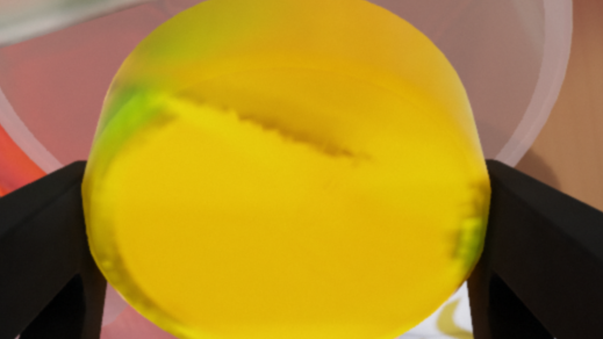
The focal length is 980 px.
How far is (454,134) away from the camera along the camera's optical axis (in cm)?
9.9

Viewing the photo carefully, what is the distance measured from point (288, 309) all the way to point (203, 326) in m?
0.010

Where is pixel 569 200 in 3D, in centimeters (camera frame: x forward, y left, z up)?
(9.3, -2.5, -0.3)

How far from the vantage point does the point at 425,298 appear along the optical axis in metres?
0.112

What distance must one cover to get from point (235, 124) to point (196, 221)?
0.044 feet

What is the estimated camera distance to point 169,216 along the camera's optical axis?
0.343ft

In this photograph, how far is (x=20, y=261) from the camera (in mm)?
84

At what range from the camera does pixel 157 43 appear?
0.337ft

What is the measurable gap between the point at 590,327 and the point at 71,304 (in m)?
0.056

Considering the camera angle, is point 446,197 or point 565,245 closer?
point 565,245

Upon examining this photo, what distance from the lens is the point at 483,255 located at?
0.109 m

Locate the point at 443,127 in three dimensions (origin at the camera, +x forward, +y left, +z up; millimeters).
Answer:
(98, -14, 4)

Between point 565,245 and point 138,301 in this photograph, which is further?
point 138,301

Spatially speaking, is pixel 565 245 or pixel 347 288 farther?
pixel 347 288

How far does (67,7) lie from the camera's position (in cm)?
12.5

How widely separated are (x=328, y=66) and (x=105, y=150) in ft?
0.081

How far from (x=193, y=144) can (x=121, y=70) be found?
15mm

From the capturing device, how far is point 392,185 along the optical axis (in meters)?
0.102

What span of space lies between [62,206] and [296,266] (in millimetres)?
27

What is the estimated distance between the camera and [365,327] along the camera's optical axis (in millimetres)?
115

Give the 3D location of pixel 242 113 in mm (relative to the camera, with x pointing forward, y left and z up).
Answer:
(96, 6, 6)
